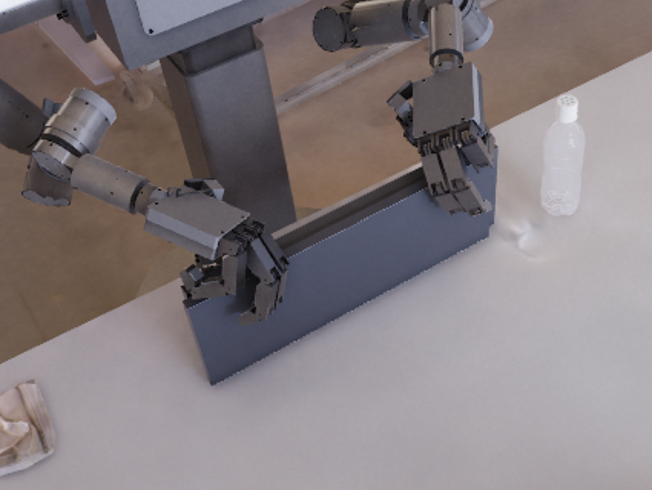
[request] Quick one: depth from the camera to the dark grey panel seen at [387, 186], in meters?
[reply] 1.44 m
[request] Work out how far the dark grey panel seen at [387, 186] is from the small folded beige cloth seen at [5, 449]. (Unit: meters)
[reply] 0.64 m
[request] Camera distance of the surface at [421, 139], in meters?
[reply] 1.39 m
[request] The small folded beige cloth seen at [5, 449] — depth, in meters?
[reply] 1.39 m
